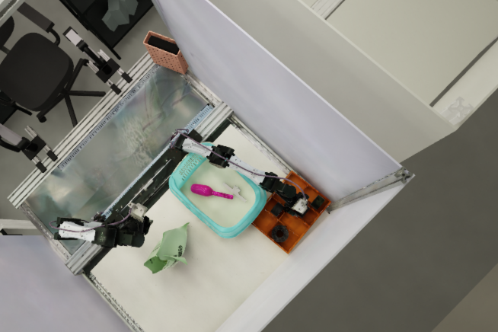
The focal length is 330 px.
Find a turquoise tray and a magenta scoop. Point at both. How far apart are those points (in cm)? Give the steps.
Turquoise tray: at (230, 221), depth ≈ 171.0 cm
Magenta scoop: at (196, 186), depth ≈ 171.6 cm
Gap across the image ≈ 25.8 cm
Depth gap = 171.6 - 171.0 = 0.6 cm
Total distance = sqrt(gap across the image^2 + depth gap^2) = sqrt(25.8^2 + 0.6^2) = 25.8 cm
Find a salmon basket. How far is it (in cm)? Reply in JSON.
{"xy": [177, 66], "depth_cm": 175.2}
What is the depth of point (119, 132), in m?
1.819
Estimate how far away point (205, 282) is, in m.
1.699
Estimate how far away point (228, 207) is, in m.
1.718
